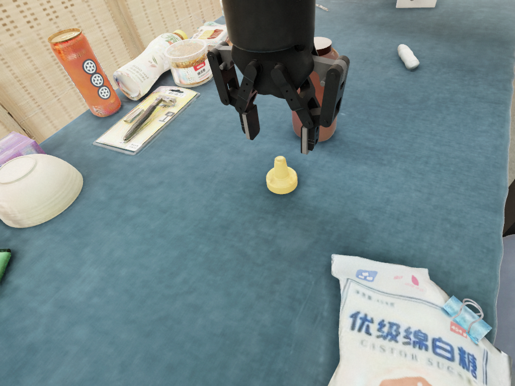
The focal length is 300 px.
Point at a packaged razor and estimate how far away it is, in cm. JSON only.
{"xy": [164, 110], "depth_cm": 56.1}
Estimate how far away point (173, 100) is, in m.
0.555
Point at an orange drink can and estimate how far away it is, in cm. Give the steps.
Pixel: (77, 64)
Opposite edges: (71, 81), (100, 63)
Size in the image = √((100 - 71)² + (81 - 63)²) = 34 px
Real size ≈ 5.7 cm
Distance from the camera = focal length · real size / size in the image = 300 · 5.7 / 34 = 50.3 cm
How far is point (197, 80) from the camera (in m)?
0.601
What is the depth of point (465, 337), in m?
0.235
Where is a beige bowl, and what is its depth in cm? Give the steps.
Pixel: (53, 191)
Opposite edges: (41, 153), (41, 223)
Size in the image = 223 - 153 = 70 px
Real size ≈ 10.1 cm
Distance from the camera = focal length · real size / size in the image = 300 · 10.1 / 70 = 43.3 cm
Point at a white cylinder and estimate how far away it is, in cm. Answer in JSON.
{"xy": [411, 63], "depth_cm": 54.3}
